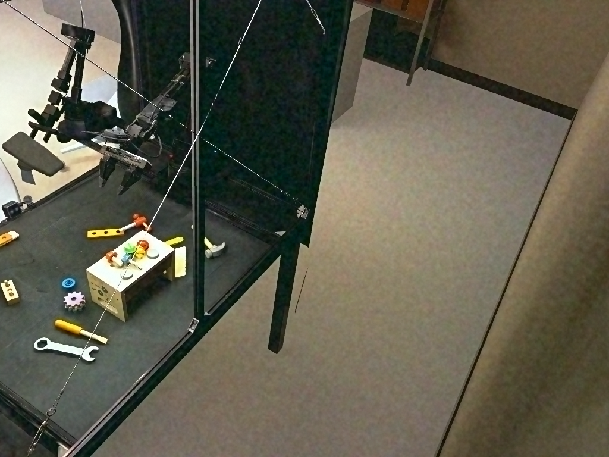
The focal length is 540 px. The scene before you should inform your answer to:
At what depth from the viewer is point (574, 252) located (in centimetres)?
122.8

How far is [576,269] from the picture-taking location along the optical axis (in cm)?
109.8

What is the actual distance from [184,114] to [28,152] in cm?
62.2

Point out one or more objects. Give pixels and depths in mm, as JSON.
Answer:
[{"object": "grey wrench", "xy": [48, 347], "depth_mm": 1376}]

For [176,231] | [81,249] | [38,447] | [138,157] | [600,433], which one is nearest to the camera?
[600,433]

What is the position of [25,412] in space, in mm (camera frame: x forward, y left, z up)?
(1240, 644, -423)

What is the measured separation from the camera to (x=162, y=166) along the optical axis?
6.603ft

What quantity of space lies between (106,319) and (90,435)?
1.128 ft

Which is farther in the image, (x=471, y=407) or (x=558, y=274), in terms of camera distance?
(x=471, y=407)

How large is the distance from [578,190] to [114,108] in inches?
67.84

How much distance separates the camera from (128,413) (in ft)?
4.268

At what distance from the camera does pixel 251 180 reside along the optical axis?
6.478 feet

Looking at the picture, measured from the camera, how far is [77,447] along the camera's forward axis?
1.196 m

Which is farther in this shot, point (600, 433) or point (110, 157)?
point (110, 157)

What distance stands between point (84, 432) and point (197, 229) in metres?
0.533

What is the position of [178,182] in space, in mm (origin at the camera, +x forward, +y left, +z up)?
(1856, 434, 157)

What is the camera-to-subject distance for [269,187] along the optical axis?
6.367ft

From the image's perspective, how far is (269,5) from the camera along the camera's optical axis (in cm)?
153.6
